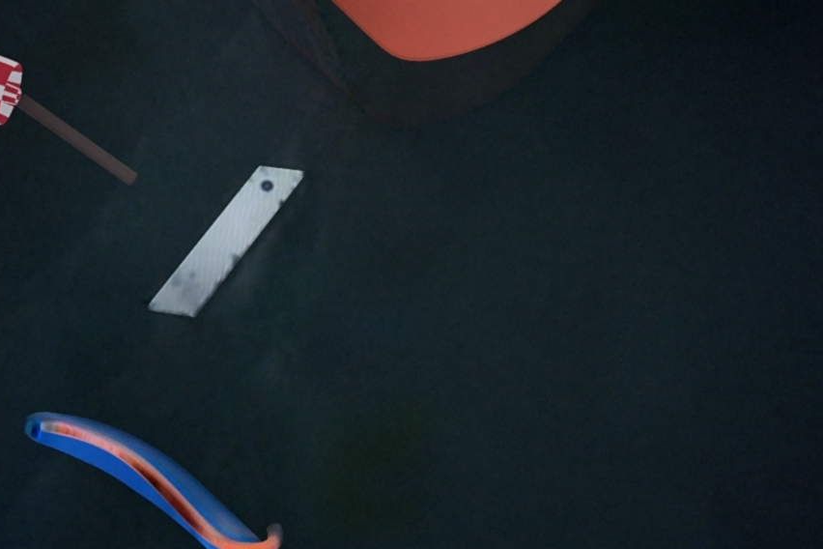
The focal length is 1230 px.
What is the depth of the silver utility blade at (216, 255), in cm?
52.8
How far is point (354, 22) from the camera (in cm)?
48.5
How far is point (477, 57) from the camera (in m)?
0.491
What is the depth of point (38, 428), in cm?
46.0
